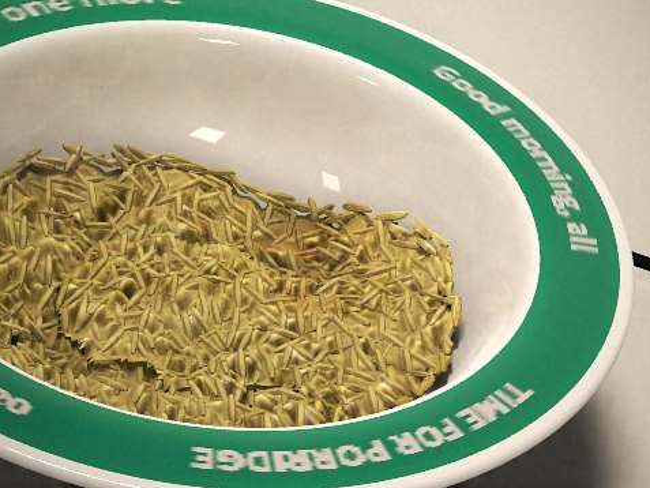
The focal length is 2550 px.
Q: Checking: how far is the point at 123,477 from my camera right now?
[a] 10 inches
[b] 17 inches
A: [b]
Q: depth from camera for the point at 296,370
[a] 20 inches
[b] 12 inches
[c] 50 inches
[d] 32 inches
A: [a]
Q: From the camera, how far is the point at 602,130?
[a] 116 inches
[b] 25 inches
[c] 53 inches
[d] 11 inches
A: [b]
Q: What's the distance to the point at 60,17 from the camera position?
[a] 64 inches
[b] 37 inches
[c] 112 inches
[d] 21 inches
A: [d]
